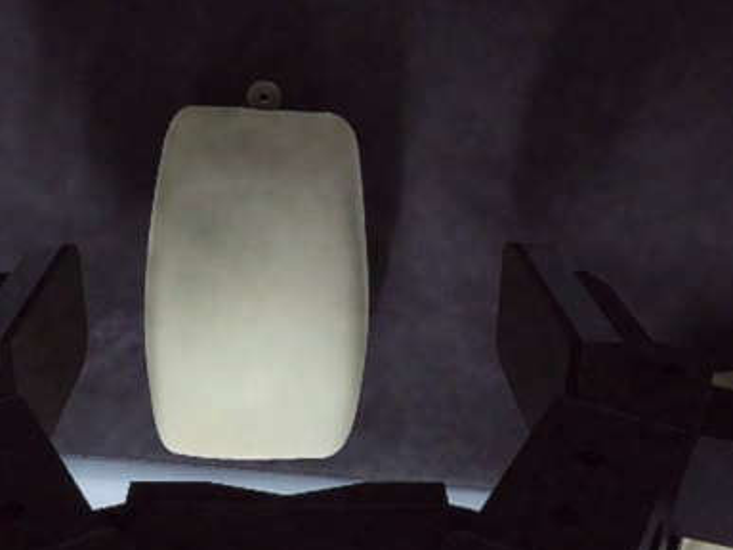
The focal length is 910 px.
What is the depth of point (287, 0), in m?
0.165
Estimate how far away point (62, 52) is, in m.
0.169
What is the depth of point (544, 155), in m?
0.174
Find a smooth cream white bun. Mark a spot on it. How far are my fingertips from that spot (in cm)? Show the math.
Where the fingertips would meet: pixel (290, 293), depth ≈ 15.4 cm
Smooth cream white bun: pixel (245, 178), depth ≈ 14.2 cm
Forward = object depth − fingertip depth = 14.2 − 15.4 = -1.2 cm
Right of the fingertips ≈ -0.7 cm
Down from the fingertips ≈ -1.9 cm
Distance = √(forward² + right² + down²) = √((-1.2)² + (-0.7)² + (-1.9)²) = 2.4 cm
